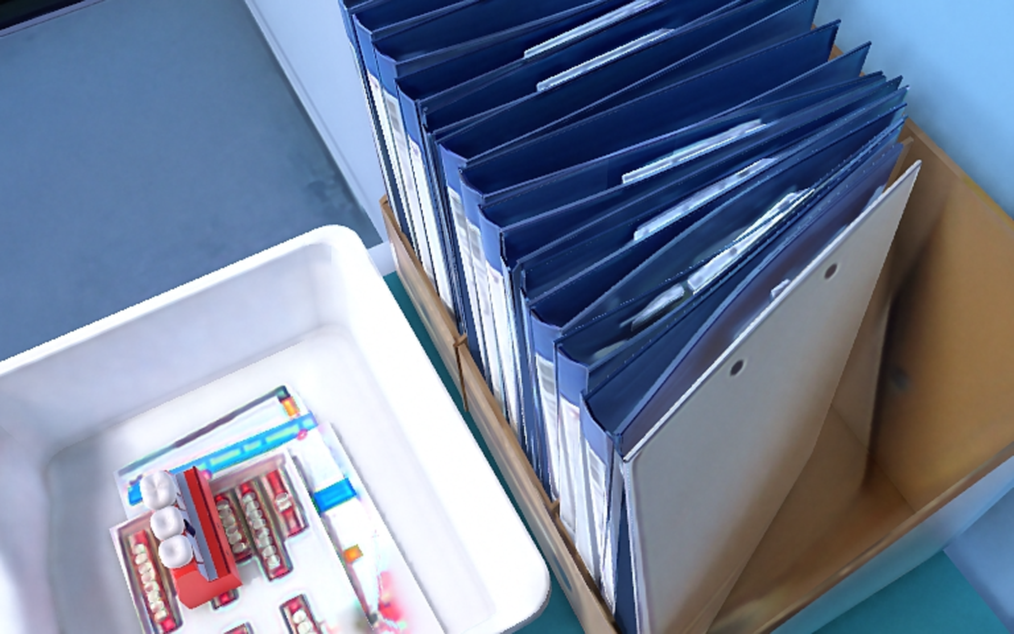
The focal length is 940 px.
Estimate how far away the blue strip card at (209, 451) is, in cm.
67.7
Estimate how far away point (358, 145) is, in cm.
156.4
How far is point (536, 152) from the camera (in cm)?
47.7
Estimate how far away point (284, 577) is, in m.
0.656
